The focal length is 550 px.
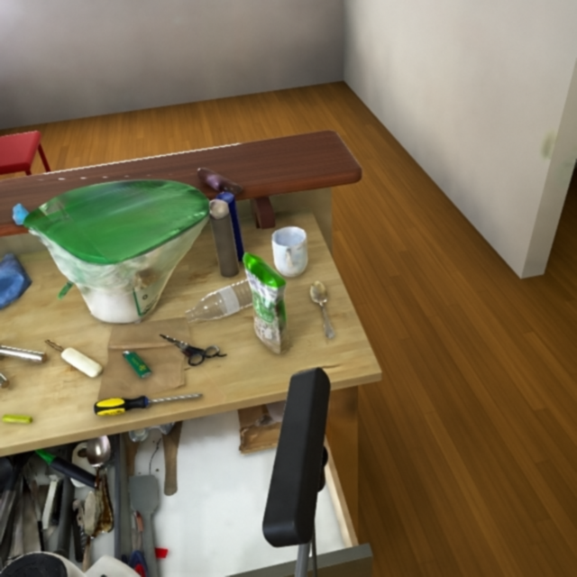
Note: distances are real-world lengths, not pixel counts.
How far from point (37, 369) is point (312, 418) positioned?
836 mm

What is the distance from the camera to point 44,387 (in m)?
1.099

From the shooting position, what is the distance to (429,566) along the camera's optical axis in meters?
1.648

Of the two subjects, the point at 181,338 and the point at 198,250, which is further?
the point at 198,250

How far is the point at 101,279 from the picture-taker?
1.082 metres

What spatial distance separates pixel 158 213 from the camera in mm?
1190

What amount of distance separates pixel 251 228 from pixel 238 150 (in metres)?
0.226

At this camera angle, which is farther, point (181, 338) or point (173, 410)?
point (181, 338)

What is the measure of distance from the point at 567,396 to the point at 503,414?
27.1cm

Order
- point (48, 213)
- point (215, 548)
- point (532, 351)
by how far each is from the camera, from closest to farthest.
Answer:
point (215, 548) → point (48, 213) → point (532, 351)

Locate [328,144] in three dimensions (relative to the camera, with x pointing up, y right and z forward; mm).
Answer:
(395, 110, 1515)

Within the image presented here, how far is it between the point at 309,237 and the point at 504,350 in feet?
4.162

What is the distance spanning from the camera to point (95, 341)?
1.193 metres

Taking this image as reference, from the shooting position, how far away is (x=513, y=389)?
213.7 cm

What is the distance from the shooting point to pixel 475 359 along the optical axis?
2.273 meters

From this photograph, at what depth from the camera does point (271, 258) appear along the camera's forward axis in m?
1.381

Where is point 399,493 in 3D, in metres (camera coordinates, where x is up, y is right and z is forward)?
(-0.683, 0.371, 1.836)
